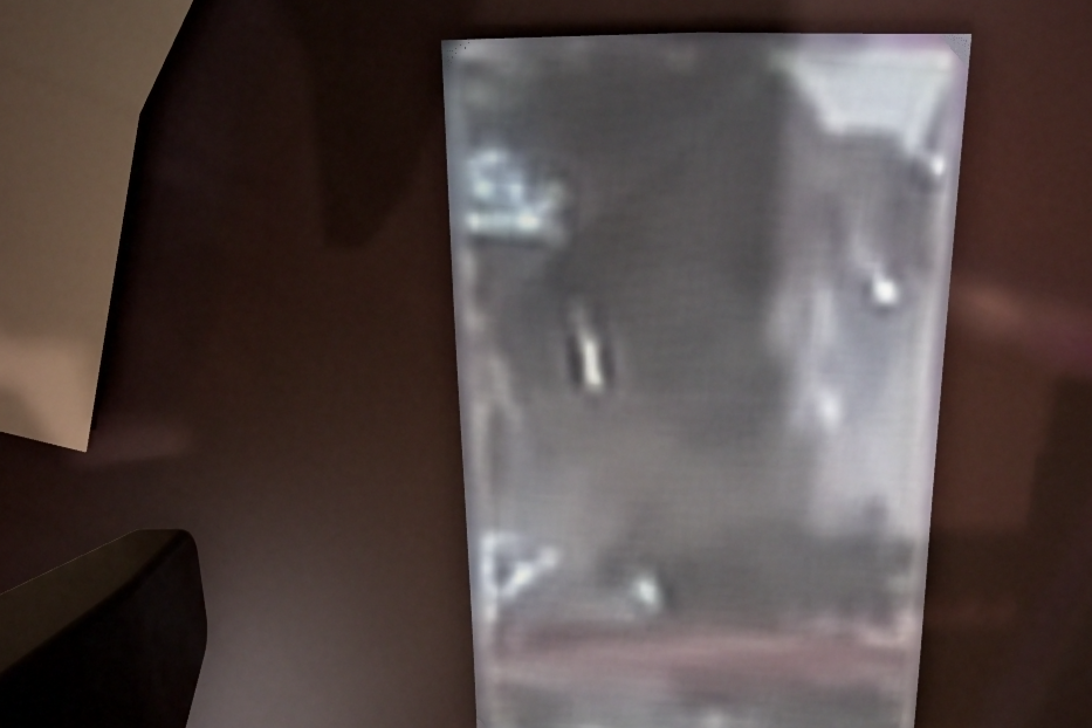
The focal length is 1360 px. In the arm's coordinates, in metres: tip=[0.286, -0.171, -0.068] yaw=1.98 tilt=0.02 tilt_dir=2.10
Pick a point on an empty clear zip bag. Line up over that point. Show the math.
Empty clear zip bag: at (708, 198)
Where the gripper would land: (694, 444)
Error right in the image ≈ 0.000 m
Error up in the image ≈ 0.025 m
Image right, in the arm's axes = (cos(yaw), sin(yaw)) = (cos(1.98), sin(1.98)) = (-0.398, 0.917)
Image up, in the arm's axes = (-sin(yaw), cos(yaw)) = (-0.917, -0.398)
Move = error right · image right + error up · image up = 0.000 · (-0.398, 0.917) + 0.025 · (-0.917, -0.398) = (-0.023, -0.010) m
Goal = tip + move = (0.286, -0.171) + (-0.023, -0.010) = (0.263, -0.181) m
Distance to move = √((-0.023)² + (-0.010)²) = 0.025 m
Lined up before moving (within 0.02 m)? 0.025 ≥ 0.02, so no
